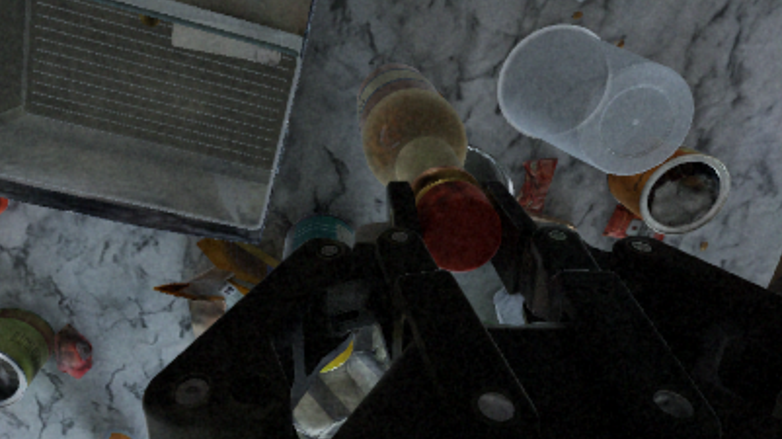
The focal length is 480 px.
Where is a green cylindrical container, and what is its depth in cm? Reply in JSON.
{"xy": [4, 350], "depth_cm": 49.8}
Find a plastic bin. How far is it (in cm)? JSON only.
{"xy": [195, 129], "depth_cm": 48.0}
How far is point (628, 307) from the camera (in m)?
0.089
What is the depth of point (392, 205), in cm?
14.6
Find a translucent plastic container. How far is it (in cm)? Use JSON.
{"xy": [619, 102], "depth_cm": 34.7}
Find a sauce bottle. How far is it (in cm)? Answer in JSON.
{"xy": [433, 131], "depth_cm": 19.4}
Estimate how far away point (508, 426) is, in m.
0.065
